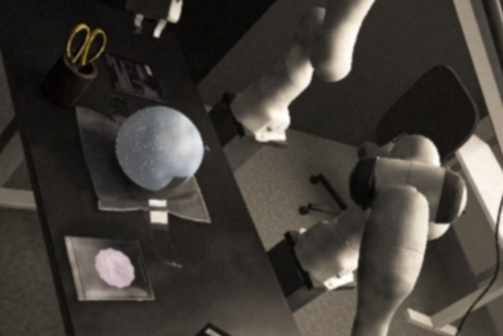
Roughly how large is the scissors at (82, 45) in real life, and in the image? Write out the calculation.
Real size ≈ 9.2 cm
Opposite edges: (68, 60), (98, 29)
Size in the image = √((98 − 68)² + (60 − 29)²) = 43 px
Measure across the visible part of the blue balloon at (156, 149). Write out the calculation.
Real size ≈ 17.8 cm
Opposite edges: (129, 178), (187, 119)
Size in the image = √((187 − 129)² + (178 − 119)²) = 83 px
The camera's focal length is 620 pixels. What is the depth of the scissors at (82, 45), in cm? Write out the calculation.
Depth = focal length × real size / size in the image = 620 × 9.2 / 43 = 132.7 cm
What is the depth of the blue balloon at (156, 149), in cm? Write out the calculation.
Depth = focal length × real size / size in the image = 620 × 17.8 / 83 = 133.0 cm
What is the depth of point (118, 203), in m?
1.301
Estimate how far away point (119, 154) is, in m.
1.319
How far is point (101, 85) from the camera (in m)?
1.521
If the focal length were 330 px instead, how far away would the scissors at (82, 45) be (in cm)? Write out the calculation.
Depth = focal length × real size / size in the image = 330 × 9.2 / 43 = 70.6 cm
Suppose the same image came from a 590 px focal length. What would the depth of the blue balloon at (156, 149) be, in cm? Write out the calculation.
Depth = focal length × real size / size in the image = 590 × 17.8 / 83 = 126.5 cm
